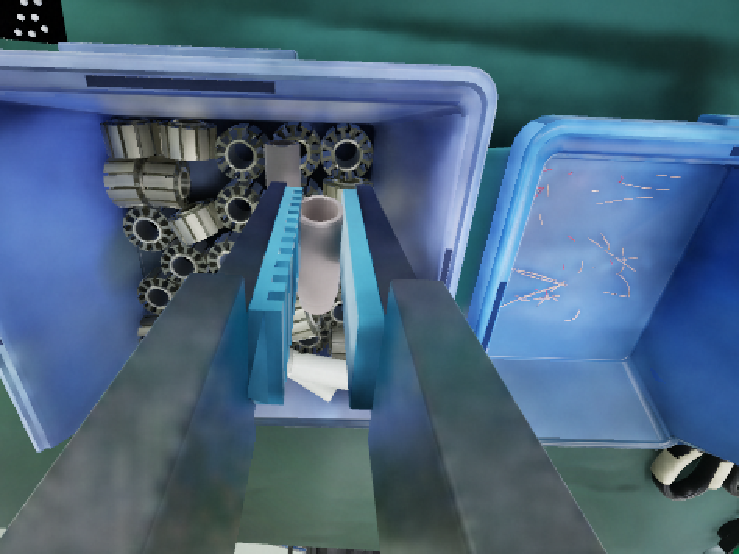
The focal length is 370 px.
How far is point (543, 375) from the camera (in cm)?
17.4
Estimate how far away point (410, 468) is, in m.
0.03
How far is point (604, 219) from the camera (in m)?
0.14
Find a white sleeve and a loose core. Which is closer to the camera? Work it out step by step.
White sleeve: pixel (325, 376), depth ≈ 14.5 cm
Loose core: pixel (176, 144), depth ≈ 11.5 cm
Compare the depths: 11.5 < 14.5
Answer: loose core
